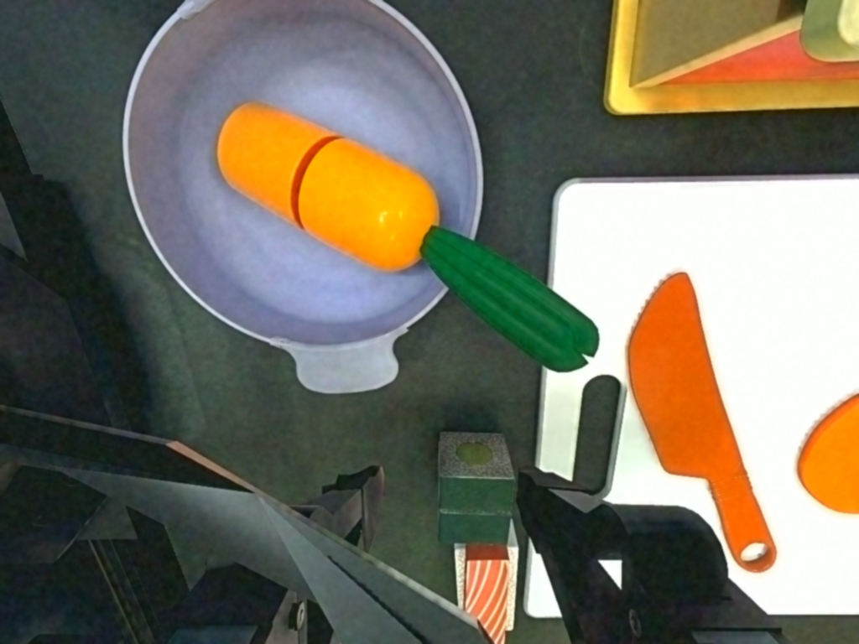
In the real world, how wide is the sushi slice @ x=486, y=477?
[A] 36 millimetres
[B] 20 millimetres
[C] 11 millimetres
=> [A]
